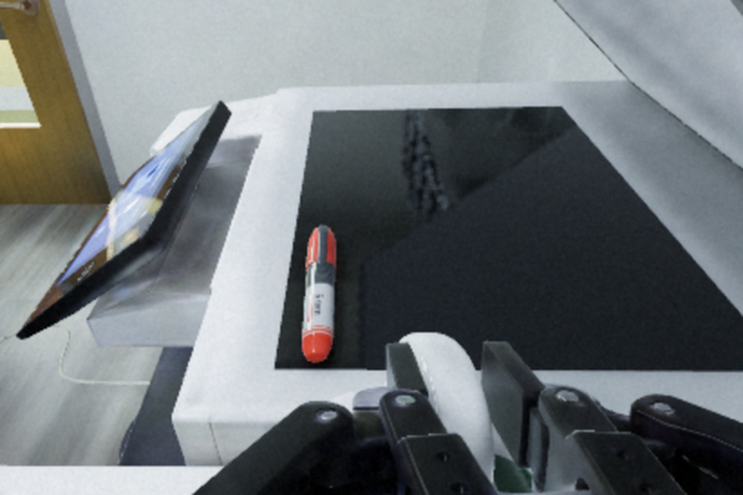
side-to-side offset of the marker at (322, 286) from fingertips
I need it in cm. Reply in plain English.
With respect to the gripper tips, the lateral displacement of the marker at (322, 286) is 4.5 centimetres left.
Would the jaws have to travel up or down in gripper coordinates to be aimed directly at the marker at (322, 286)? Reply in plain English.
For pointing at the marker at (322, 286), the required vertical shift in the end effector's frame is down.
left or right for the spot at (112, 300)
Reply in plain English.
Relative to the end effector, the spot at (112, 300) falls on the left.
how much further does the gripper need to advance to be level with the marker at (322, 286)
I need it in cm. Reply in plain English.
Ignoring sideways offset, the marker at (322, 286) is ahead of the fingertips along the gripper's pointing direction by 19.6 centimetres.
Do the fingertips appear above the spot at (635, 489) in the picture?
Yes.
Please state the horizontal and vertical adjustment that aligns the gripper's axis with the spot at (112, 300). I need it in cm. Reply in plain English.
To line the gripper up with the spot at (112, 300) in its own frame, it should move 23.1 centimetres left and 6.1 centimetres down.
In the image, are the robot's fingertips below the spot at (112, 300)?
Yes.
